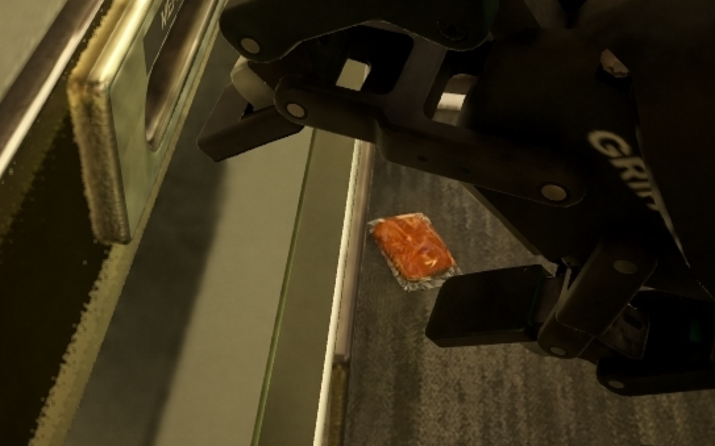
the orange-red packet seen at x=428, y=266 depth from viewpoint (mm) = 1361
the point at x=552, y=58 distance from lens (mm) = 156
the point at x=298, y=307 distance from viewpoint (mm) = 262
distance from camera to the point at x=138, y=187 (mm) = 241
